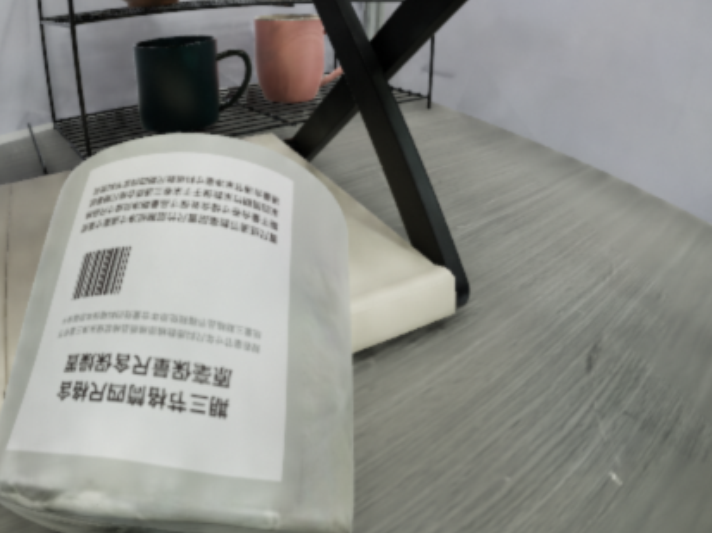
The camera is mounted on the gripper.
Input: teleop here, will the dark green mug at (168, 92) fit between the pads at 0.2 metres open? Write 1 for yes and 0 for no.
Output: 1
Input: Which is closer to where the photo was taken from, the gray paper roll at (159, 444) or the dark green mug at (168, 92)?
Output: The gray paper roll
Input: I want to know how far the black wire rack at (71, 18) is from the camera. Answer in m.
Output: 0.359 metres
